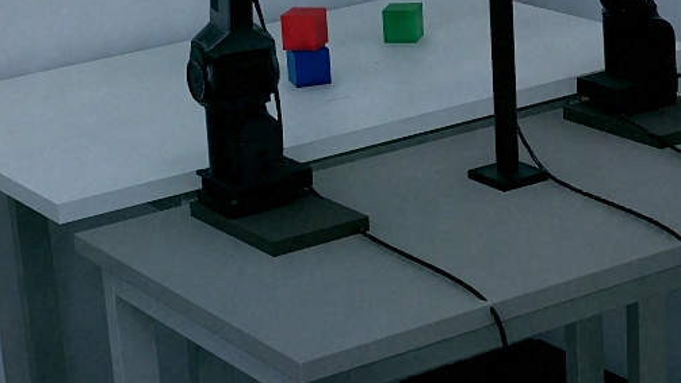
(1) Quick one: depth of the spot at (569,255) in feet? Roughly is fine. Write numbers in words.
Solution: Seven feet.
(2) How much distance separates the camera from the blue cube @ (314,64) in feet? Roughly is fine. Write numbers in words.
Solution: Nine feet.
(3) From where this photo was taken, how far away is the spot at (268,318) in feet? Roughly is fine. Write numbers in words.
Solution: Seven feet.
